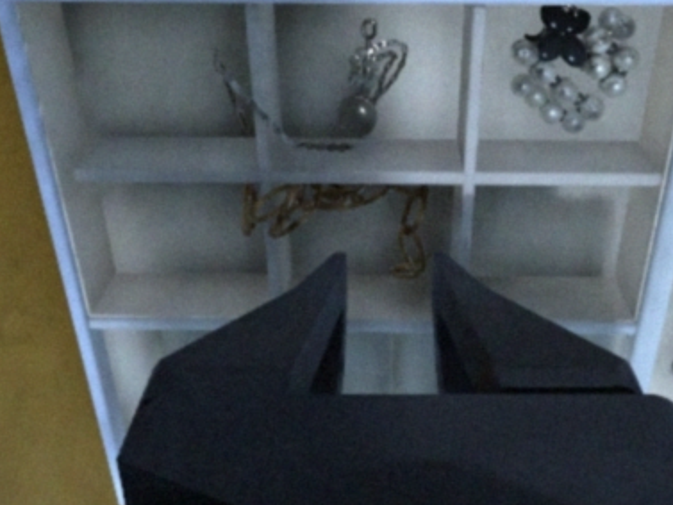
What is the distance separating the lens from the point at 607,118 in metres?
0.168

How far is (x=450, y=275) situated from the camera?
144mm

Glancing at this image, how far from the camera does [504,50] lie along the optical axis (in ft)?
0.528

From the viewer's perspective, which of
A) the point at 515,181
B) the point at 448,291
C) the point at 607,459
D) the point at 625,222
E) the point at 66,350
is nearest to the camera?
the point at 607,459

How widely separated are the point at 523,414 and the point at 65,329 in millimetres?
169

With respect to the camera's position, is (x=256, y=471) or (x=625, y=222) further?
(x=625, y=222)

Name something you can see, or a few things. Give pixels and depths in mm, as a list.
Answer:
- silver necklace (348, 118): 168 mm
- gold link chain (250, 216): 162 mm
- white pearl bracelet (609, 27): 152 mm

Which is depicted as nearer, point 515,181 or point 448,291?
point 448,291

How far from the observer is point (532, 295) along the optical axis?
0.619 feet

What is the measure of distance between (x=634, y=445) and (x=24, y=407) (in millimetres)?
209

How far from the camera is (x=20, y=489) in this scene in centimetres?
26.4

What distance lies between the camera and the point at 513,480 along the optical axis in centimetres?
8.3

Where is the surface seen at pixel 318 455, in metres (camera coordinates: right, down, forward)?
(-0.002, 0.024, 0.088)

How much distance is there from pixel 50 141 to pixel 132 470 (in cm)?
9.9

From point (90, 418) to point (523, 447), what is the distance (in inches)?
7.43

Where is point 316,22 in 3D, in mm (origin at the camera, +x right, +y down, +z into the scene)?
(-4, -54, 161)

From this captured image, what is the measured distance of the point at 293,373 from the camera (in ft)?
0.325

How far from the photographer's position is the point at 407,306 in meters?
0.187
